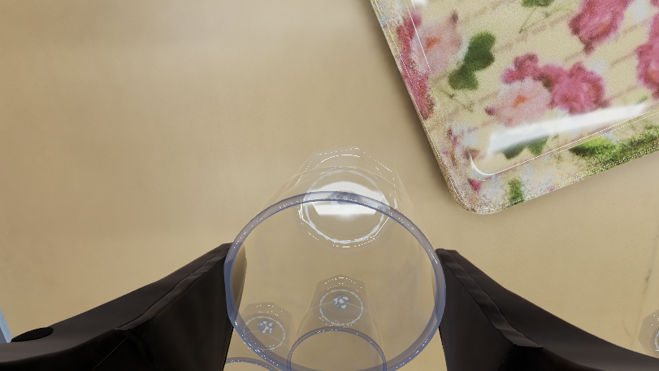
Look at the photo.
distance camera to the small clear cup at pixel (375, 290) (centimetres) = 16.8
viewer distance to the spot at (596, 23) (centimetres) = 26.1
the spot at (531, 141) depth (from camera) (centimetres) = 29.1
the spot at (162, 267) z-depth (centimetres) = 35.4
